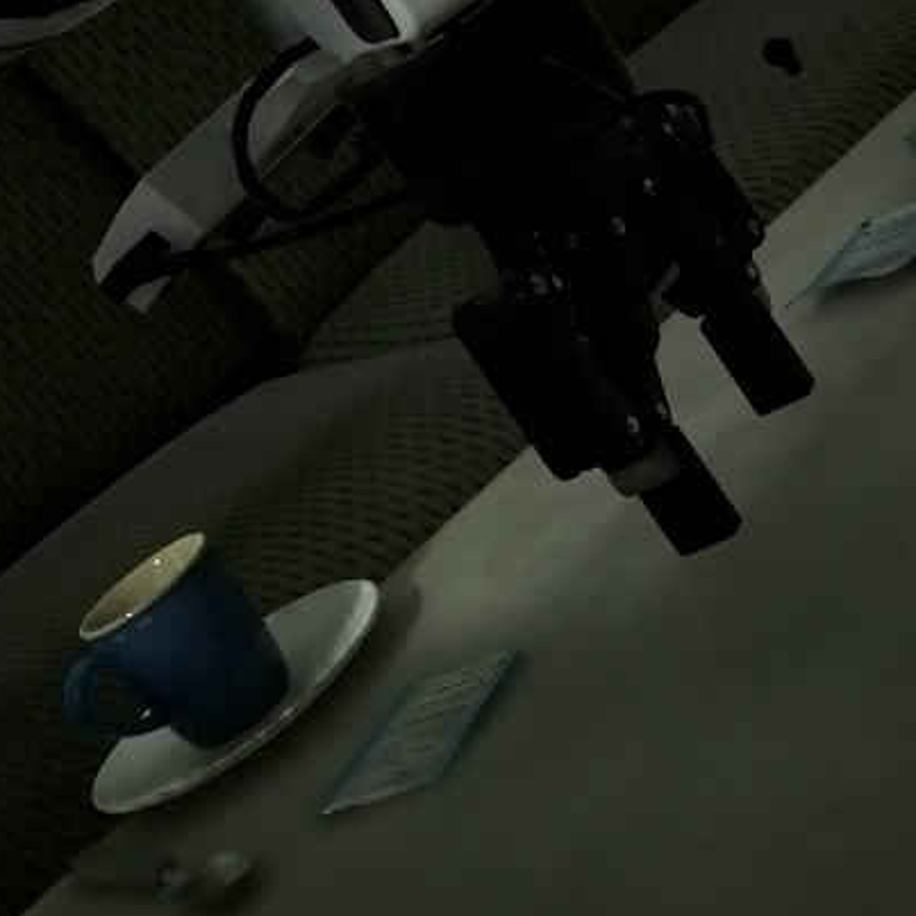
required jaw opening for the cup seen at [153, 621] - 82 millimeters
